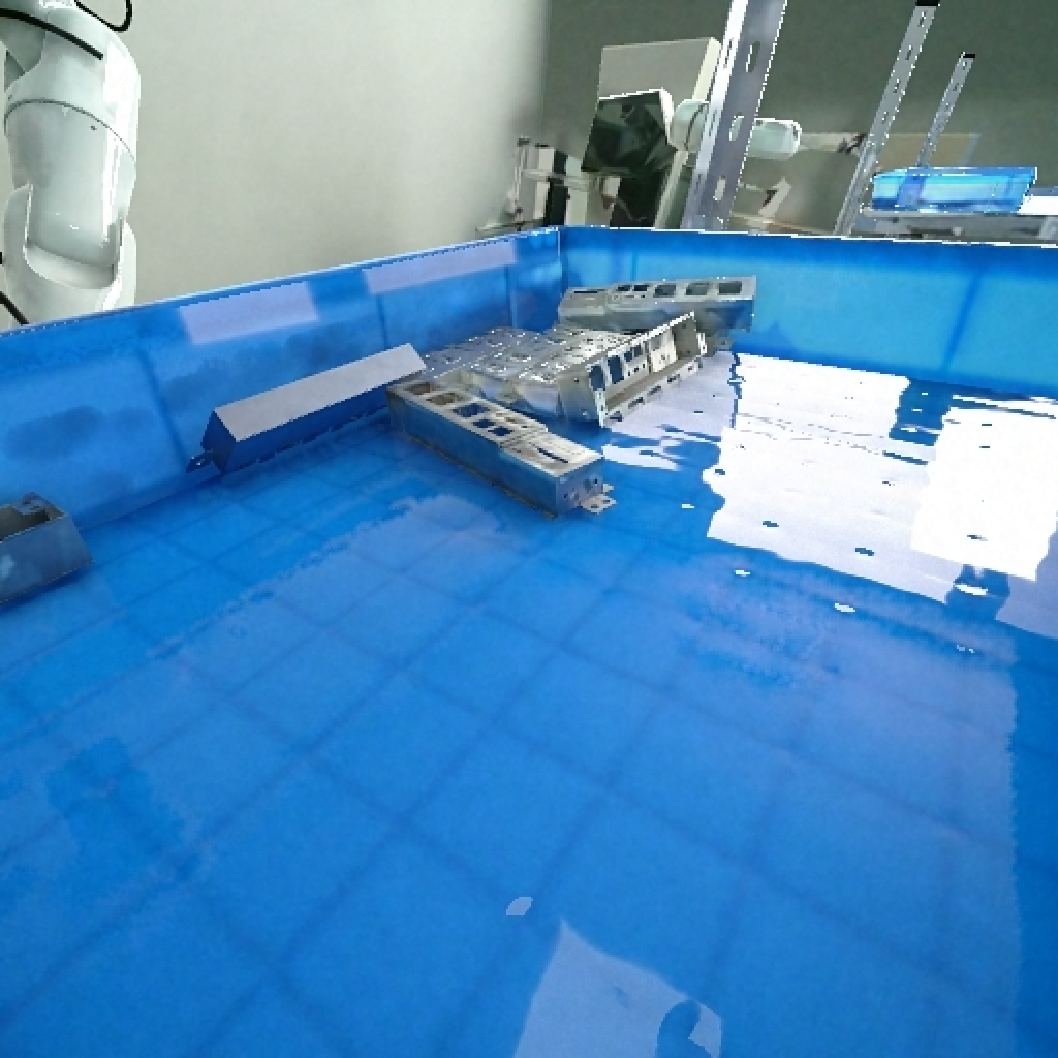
* **the silver metal bracket at 242,447 size along longest axis:** 115 mm
